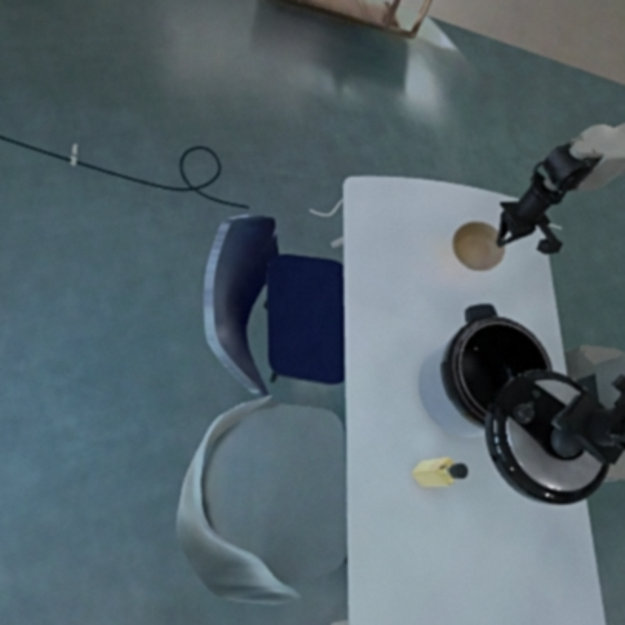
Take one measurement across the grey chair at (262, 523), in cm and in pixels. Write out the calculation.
True span ≈ 50.0 cm
Edges: (262, 399), (262, 603)
Apparent span = 603 - 399 = 204 px
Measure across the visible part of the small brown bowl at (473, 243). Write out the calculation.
True span ≈ 10.8 cm
Edges: (478, 221), (478, 270)
Apparent span = 270 - 221 = 49 px
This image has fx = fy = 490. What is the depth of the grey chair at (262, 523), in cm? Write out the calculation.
Depth = focal length · true span / apparent span = 490 · 50.0 / 204 = 120.1 cm
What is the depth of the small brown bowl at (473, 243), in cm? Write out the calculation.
Depth = focal length · true span / apparent span = 490 · 10.8 / 49 = 108.0 cm
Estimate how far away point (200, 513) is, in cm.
96.7
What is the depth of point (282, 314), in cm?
149.5
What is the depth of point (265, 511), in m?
1.31
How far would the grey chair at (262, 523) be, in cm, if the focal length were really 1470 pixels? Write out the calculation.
Depth = focal length · true span / apparent span = 1470 · 50.0 / 204 = 360.3 cm
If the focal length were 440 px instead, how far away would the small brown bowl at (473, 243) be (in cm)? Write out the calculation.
Depth = focal length · true span / apparent span = 440 · 10.8 / 49 = 97.0 cm
